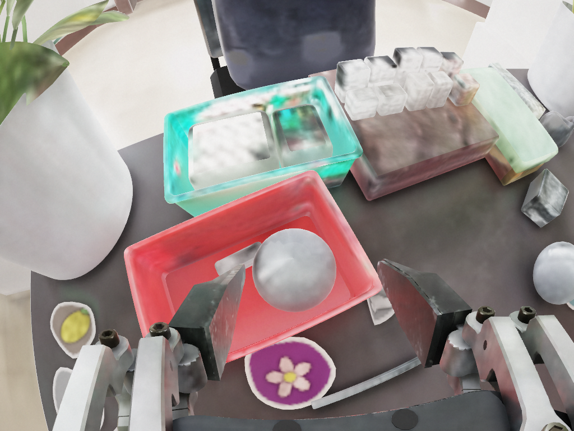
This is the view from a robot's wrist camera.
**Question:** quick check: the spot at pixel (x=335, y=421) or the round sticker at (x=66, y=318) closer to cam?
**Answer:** It looks like the spot at pixel (x=335, y=421) is nearer.

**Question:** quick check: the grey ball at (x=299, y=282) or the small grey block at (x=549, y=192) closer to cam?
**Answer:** It looks like the grey ball is nearer.

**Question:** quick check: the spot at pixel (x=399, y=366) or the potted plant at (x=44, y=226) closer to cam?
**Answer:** It looks like the potted plant at (x=44, y=226) is nearer.

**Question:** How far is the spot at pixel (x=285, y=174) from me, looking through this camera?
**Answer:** Roughly 202 mm.

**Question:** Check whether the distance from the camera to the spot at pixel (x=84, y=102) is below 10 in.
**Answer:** Yes.

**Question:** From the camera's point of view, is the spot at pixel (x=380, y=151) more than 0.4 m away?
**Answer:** No.

